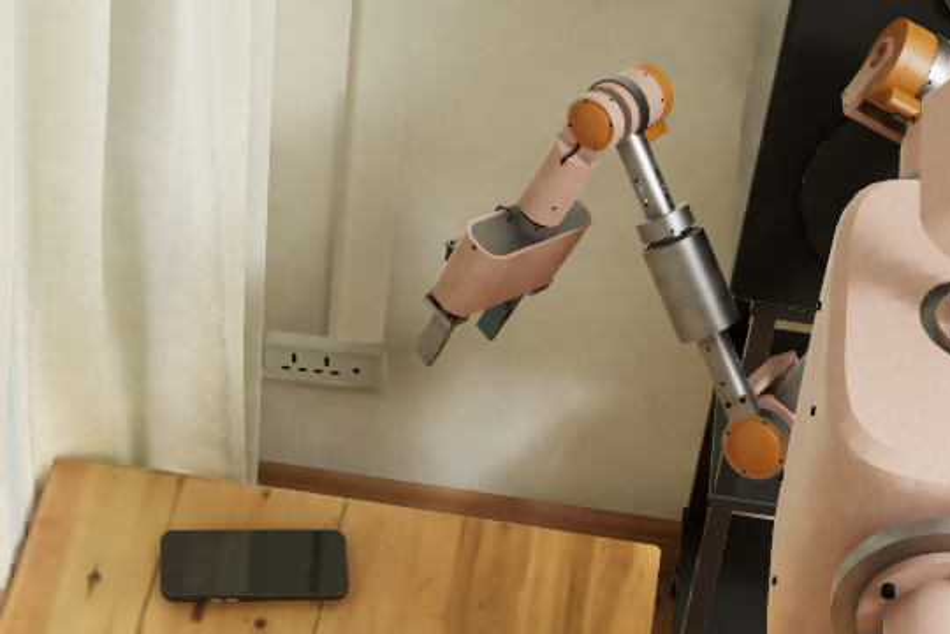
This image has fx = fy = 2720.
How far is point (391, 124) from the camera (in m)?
2.84
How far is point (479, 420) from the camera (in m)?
3.14
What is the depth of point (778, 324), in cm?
300.4
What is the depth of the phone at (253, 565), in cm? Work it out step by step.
Physical span ~ 16.7 cm
Opposite edges: (160, 565), (347, 565)
Apparent span = 347 - 160 = 187 px
Depth = focal length * physical span / apparent span = 2720 * 16.7 / 187 = 242.9 cm
